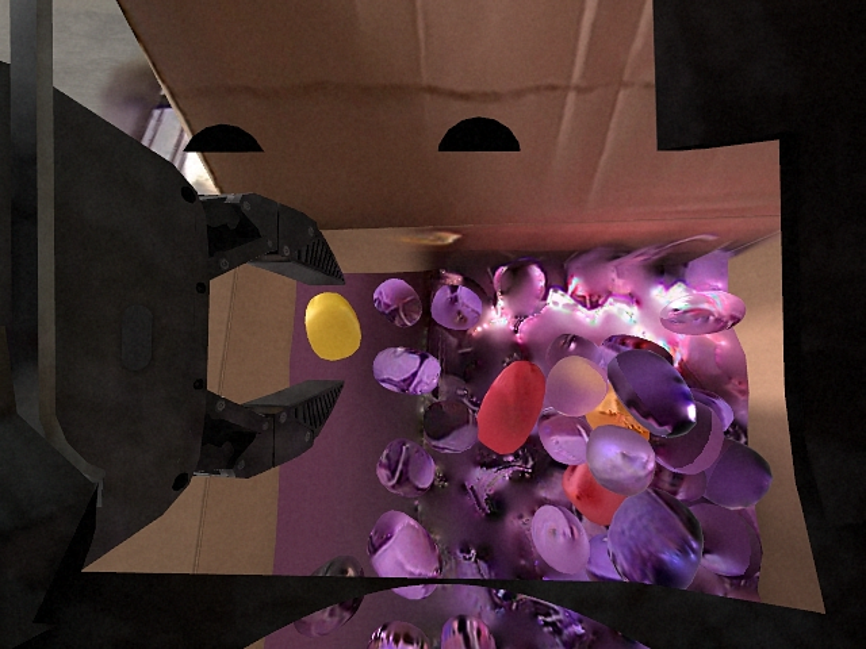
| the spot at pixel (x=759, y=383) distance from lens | 20 cm |
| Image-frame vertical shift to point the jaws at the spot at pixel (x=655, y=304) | up |
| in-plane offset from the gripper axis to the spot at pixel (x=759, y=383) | right 32 cm, down 4 cm |
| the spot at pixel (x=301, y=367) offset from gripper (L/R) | left 3 cm |
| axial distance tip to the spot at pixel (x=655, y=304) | 4 cm |
